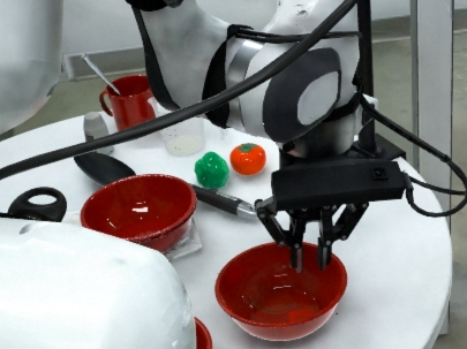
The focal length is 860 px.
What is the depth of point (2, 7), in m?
0.361
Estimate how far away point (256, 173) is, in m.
1.348
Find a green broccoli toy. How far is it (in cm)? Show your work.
Position in the image: (209, 168)
Edge pixels: (198, 159), (224, 185)
Apparent size = √((224 - 198)² + (185 - 159)²) = 37 px
Real size ≈ 5.7 cm
Distance from the camera = focal length × real size / apparent size = 860 × 5.7 / 37 = 132.5 cm
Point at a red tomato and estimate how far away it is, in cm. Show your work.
Position in the image: (242, 159)
Edge pixels: (229, 159), (266, 159)
Apparent size = 266 - 229 = 37 px
Real size ≈ 5.7 cm
Distance from the camera = focal length × real size / apparent size = 860 × 5.7 / 37 = 132.5 cm
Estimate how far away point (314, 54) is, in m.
0.784
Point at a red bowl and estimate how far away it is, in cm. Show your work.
Position in the image: (168, 196)
Edge pixels: (80, 219), (195, 196)
Apparent size = √((195 - 80)² + (219 - 196)²) = 117 px
Real size ≈ 16.2 cm
Distance from the camera = focal length × real size / apparent size = 860 × 16.2 / 117 = 119.1 cm
